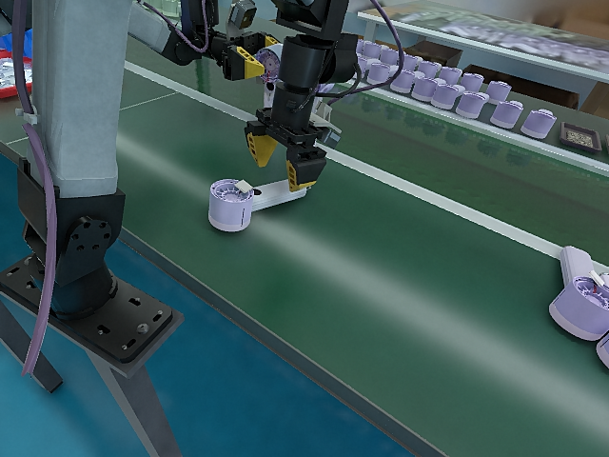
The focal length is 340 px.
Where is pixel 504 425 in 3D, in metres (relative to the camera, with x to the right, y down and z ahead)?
(0.209, 0.205, 0.357)

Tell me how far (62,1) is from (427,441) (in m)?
0.47

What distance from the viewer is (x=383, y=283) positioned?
0.48 m

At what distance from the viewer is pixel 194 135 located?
73.2cm

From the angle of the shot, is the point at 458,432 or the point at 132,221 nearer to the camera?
the point at 458,432

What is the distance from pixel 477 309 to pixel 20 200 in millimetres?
535

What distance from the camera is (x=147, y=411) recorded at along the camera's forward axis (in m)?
0.57

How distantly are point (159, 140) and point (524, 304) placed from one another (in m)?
0.71

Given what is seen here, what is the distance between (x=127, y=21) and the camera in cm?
26.4

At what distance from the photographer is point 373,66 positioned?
1.07 meters

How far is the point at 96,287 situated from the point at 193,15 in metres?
0.58

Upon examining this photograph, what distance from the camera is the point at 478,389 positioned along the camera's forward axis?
382 mm

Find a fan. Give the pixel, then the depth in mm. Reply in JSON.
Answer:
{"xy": [229, 194], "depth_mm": 524}

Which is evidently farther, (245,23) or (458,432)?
(245,23)

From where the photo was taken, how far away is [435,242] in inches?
22.12

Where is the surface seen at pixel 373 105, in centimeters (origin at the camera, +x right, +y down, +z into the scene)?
(20.3, -36.3, 101.1)

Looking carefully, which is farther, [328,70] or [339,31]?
[328,70]

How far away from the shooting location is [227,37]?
68.8 cm
